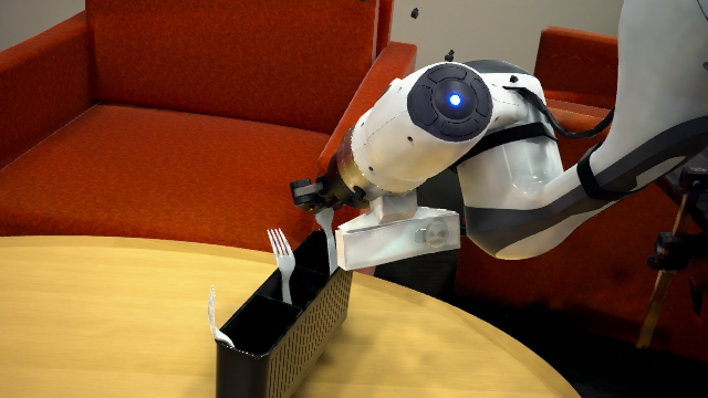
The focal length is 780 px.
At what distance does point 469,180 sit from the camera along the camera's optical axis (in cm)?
71.0

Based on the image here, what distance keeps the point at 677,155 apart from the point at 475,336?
1.551 ft

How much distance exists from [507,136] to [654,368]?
4.567 ft

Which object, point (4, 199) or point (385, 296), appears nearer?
point (385, 296)

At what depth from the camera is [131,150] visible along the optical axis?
1686 millimetres

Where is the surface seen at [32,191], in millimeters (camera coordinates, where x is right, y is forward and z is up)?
(-622, 1507, 14)

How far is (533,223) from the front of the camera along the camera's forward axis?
2.182 ft

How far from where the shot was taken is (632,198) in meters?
1.52

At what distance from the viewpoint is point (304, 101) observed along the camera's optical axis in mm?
1840

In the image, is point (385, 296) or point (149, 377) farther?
point (385, 296)

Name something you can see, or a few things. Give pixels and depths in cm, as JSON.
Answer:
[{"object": "white fork", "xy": [283, 264], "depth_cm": 88.3}, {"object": "plastic utensil", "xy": [210, 304], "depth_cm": 73.9}]

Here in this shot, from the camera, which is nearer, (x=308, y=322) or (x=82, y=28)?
(x=308, y=322)

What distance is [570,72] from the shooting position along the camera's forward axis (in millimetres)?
2255

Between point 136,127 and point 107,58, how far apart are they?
0.22 m

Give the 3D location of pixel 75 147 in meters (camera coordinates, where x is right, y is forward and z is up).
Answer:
(-0.604, 1.690, 0.112)

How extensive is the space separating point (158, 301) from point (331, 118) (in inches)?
36.26

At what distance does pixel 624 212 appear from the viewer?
153.5cm

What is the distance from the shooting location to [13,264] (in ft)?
3.47
